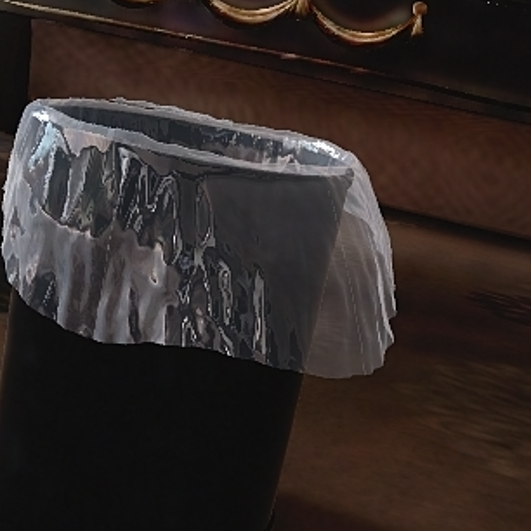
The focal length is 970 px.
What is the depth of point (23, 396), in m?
0.59
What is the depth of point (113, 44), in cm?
220.6
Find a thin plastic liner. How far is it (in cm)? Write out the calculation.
Location: (94, 200)
Opposite edges: (3, 203), (392, 264)
Apparent span = sqrt((392 - 3)^2 + (264 - 203)^2) = 394 px
Physical span ≈ 23.7 cm
Depth = focal length * physical span / apparent span = 970 * 23.7 / 394 = 58.3 cm
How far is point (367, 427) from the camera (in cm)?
91.6
